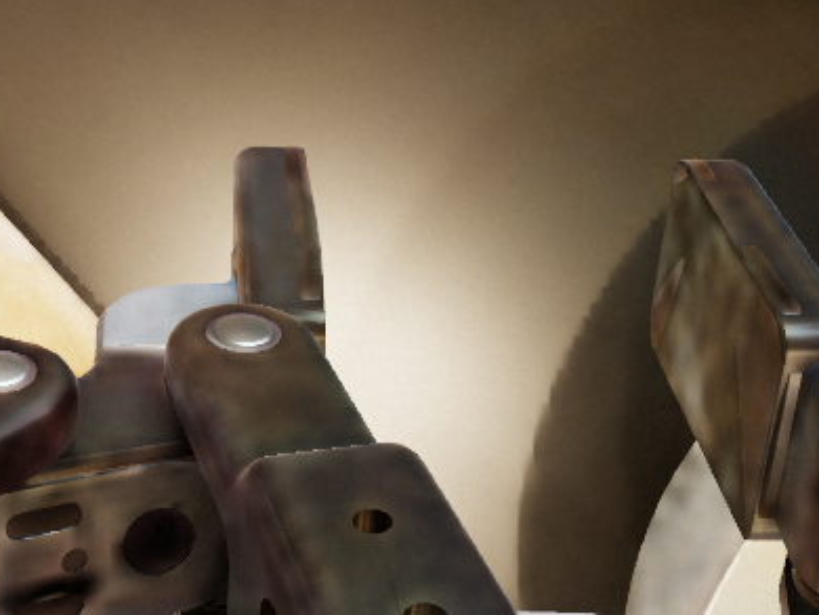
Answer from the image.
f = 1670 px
Q1. Is point (754,68) on the gripper's right or left side?
(A) right
(B) left
A1. (A) right

Q2. How far in front of the end effector tip, along its axis, is point (754,68)?
(A) 27.1 cm
(B) 14.9 cm
A2. (B) 14.9 cm

